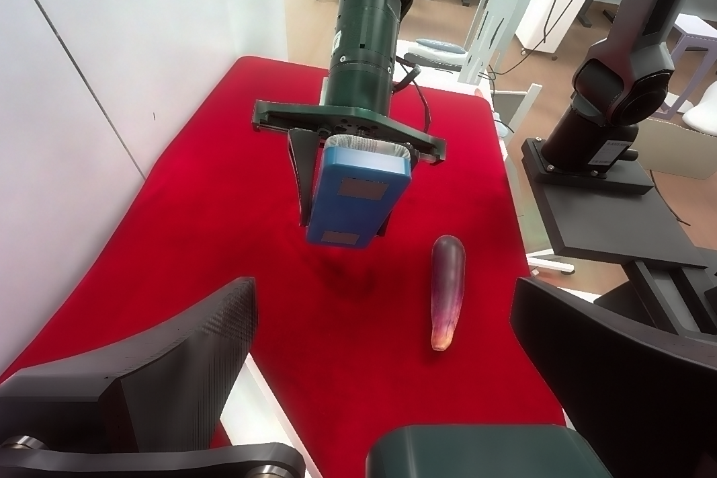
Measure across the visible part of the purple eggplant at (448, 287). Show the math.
Real size ≈ 14.2 cm
Opposite edges: (448, 235), (448, 346)
Size in pixels = 346 - 235 = 111 px
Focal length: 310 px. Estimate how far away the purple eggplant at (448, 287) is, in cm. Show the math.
Depth = focal length * real size / size in pixels = 310 * 14.2 / 111 = 39.7 cm
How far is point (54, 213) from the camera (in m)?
0.367
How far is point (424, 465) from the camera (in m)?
0.026
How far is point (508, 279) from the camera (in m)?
0.443
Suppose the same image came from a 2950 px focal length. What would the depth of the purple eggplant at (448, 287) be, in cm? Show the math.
Depth = focal length * real size / size in pixels = 2950 * 14.2 / 111 = 377.4 cm
